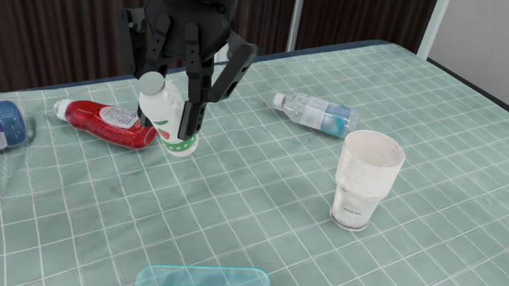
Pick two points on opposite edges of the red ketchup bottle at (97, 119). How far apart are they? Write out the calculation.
Actual size: about 14.9 cm
Edge pixels: (65, 110), (155, 136)
Size in pixels = sqrt((155 - 65)^2 + (136 - 110)^2) = 94 px
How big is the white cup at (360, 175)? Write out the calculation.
Actual size: about 14.4 cm
Edge pixels: (337, 224), (382, 133)
Size in pixels = sqrt((382 - 337)^2 + (224 - 133)^2) = 102 px
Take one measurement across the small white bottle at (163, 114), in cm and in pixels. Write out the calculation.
Actual size: about 3.4 cm
Edge pixels: (151, 123), (182, 103)
Size in pixels = sqrt((182 - 151)^2 + (123 - 103)^2) = 37 px
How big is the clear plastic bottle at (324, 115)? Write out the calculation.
Actual size: about 14.1 cm
Edge pixels: (282, 102), (356, 126)
Size in pixels = sqrt((356 - 282)^2 + (126 - 102)^2) = 78 px
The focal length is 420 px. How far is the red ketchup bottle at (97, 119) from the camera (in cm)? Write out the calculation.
Depth = focal length * actual size / size in pixels = 420 * 14.9 / 94 = 66.6 cm
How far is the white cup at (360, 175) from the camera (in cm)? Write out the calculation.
Depth = focal length * actual size / size in pixels = 420 * 14.4 / 102 = 59.3 cm
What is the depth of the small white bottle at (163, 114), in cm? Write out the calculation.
Depth = focal length * actual size / size in pixels = 420 * 3.4 / 37 = 38.6 cm
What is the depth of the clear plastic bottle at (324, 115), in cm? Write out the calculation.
Depth = focal length * actual size / size in pixels = 420 * 14.1 / 78 = 75.9 cm
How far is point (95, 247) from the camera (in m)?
0.530
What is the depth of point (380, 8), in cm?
121.8
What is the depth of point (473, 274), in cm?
56.6
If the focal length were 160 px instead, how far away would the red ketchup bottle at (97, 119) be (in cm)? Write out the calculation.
Depth = focal length * actual size / size in pixels = 160 * 14.9 / 94 = 25.4 cm
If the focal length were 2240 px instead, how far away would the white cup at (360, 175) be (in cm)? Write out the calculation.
Depth = focal length * actual size / size in pixels = 2240 * 14.4 / 102 = 316.2 cm
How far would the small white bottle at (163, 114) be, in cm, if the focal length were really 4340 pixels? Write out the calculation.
Depth = focal length * actual size / size in pixels = 4340 * 3.4 / 37 = 398.8 cm
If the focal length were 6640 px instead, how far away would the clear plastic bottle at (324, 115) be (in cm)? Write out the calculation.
Depth = focal length * actual size / size in pixels = 6640 * 14.1 / 78 = 1200.3 cm
